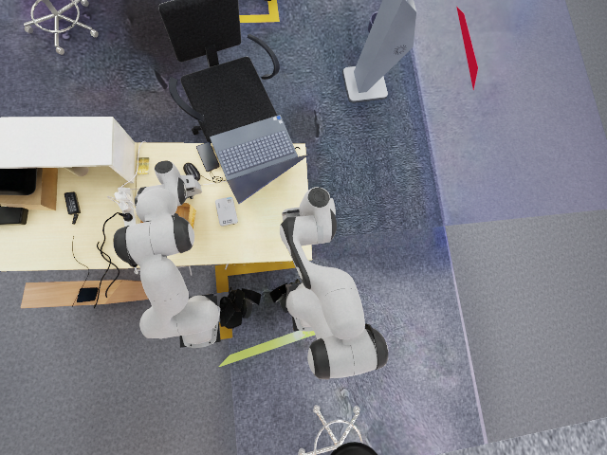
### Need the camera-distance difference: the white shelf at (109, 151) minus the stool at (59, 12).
-1.00 m.

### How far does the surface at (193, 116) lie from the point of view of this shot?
1.73 m.

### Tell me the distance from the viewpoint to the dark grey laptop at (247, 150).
1.60 m.

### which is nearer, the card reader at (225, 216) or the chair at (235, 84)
The card reader.

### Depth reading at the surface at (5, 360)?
1.95 m.

